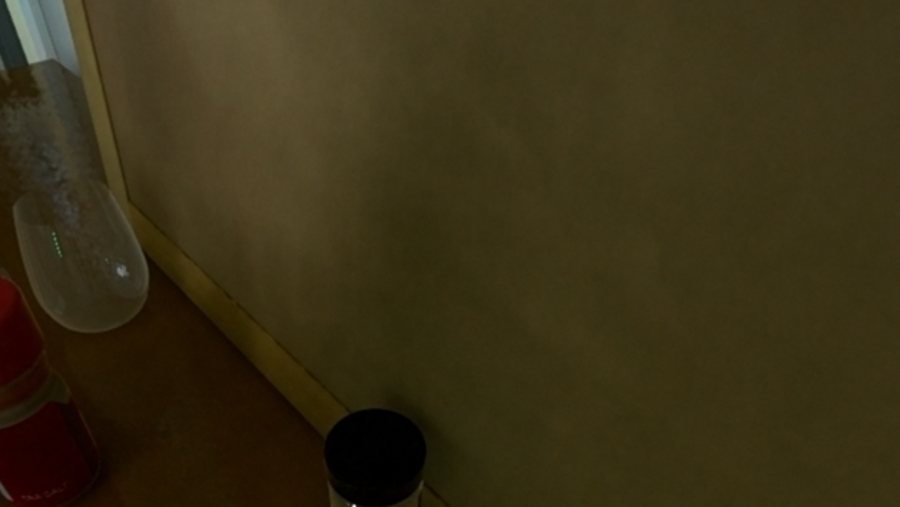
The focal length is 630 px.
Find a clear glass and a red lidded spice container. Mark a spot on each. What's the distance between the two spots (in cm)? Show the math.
Clear glass: at (70, 244), depth ≈ 40.2 cm
Red lidded spice container: at (10, 443), depth ≈ 31.1 cm
Difference across the image ≈ 11.2 cm
Depth difference = 40.2 - 31.1 = 9.1 cm
Distance = sqrt(difference across the image^2 + depth difference^2) = sqrt(11.2^2 + 9.1^2) = 14.4 cm
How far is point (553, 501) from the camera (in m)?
0.238
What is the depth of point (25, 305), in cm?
29.6
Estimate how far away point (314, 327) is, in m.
0.341
